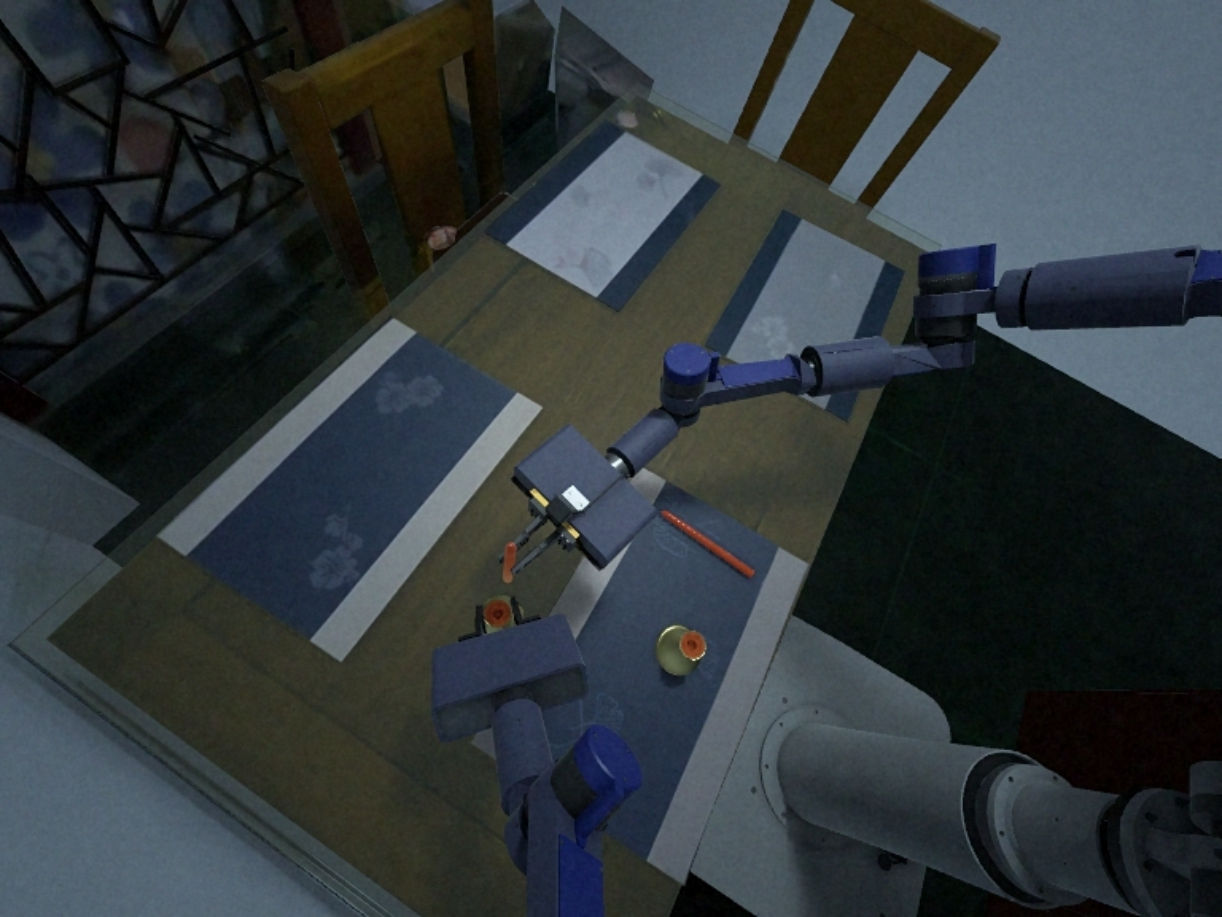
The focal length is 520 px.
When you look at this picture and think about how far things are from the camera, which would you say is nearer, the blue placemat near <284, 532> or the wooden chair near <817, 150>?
blue placemat
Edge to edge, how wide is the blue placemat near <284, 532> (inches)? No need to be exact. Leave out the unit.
12
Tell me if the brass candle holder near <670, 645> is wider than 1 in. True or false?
True
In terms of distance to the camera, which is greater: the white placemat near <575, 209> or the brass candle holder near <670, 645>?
white placemat
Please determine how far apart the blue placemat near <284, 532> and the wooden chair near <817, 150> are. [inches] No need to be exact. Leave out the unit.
70
